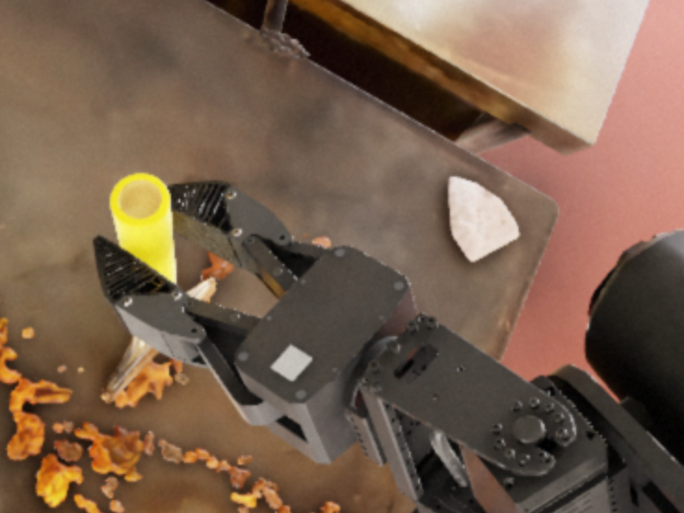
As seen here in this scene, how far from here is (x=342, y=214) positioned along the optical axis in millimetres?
914

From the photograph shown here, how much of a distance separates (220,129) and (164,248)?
0.685 ft

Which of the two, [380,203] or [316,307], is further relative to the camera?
[380,203]

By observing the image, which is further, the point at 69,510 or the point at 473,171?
the point at 473,171

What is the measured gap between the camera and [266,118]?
35.44 inches

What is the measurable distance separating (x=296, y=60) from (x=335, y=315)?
33.5 cm

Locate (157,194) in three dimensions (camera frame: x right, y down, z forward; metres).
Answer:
(-0.089, -0.030, 0.671)

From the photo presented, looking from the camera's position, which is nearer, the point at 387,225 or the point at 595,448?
the point at 595,448

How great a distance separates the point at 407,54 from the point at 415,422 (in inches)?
17.00

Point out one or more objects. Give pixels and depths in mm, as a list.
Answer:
- pinkish white wedge [480,235]: 941 mm
- yellow handled metal scraper [132,209]: 668 mm
- fried food scrap [157,372]: 847 mm

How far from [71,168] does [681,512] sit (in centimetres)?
45.9

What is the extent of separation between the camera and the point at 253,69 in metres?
0.900

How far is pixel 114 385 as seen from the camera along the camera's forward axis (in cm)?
81.6

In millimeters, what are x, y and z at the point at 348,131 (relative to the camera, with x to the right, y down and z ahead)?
(4, -83, 922)

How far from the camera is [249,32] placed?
0.902m

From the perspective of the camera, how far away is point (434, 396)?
0.562 metres

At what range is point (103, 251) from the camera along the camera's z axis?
0.691 m

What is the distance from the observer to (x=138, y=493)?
84.0 centimetres
